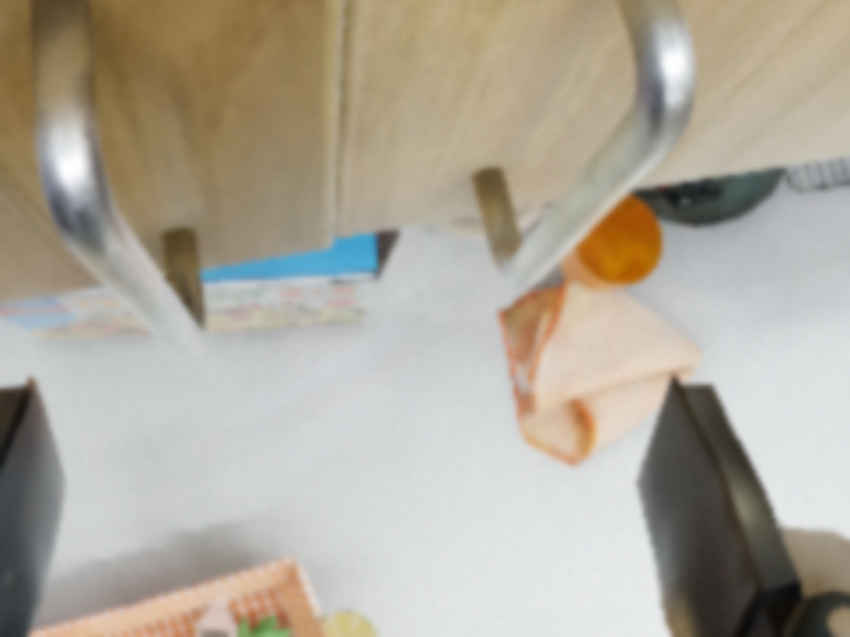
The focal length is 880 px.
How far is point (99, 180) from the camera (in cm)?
9.9
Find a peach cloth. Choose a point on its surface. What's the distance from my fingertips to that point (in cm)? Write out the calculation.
Where the fingertips would meet: at (354, 384), depth ≈ 13.0 cm
Peach cloth: at (568, 372), depth ≈ 71.7 cm
Ahead = object depth - fingertip depth = 71.7 - 13.0 = 58.7 cm
Right of the fingertips ≈ 19.0 cm
Down from the fingertips ≈ 5.8 cm
Distance = √(ahead² + right² + down²) = √(58.7² + 19.0² + 5.8²) = 62.0 cm
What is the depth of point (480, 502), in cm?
71.4
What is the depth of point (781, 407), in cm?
73.6
